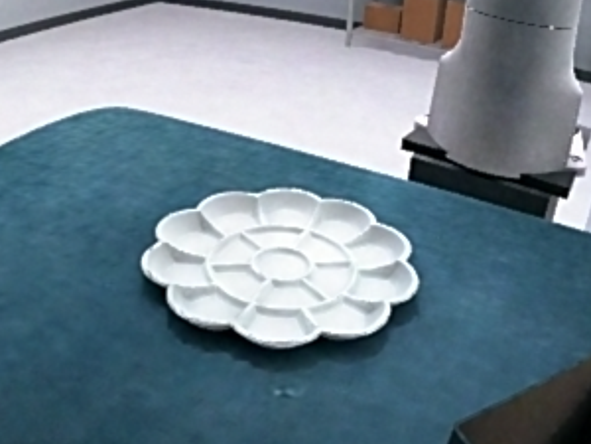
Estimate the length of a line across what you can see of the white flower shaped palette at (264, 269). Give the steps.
Physical size ~ 17.2 cm
Endpoints: (142, 269), (413, 269)
Apparent size = 413 - 142 = 271 px
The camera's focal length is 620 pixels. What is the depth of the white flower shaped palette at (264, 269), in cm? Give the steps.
Distance from the camera = focal length * physical size / apparent size = 620 * 17.2 / 271 = 39.4 cm
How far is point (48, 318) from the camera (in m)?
0.343
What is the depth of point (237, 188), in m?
0.506
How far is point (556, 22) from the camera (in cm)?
49.6
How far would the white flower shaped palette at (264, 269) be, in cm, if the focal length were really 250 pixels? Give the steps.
Distance from the camera = focal length * physical size / apparent size = 250 * 17.2 / 271 = 15.9 cm
